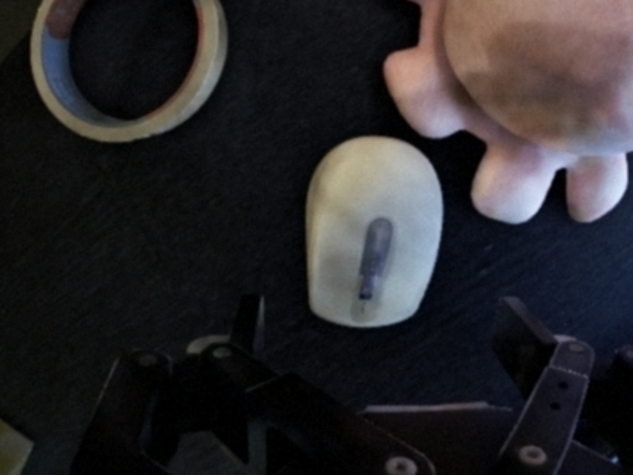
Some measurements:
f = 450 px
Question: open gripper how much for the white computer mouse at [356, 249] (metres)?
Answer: 0.059 m, roughly.

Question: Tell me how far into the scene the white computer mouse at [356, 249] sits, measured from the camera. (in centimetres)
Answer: Its depth is about 19.0 cm.

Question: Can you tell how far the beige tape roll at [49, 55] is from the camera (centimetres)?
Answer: Its depth is about 18.2 cm.

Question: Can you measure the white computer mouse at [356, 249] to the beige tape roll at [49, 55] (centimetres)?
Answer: Somewhere around 16.9 cm.

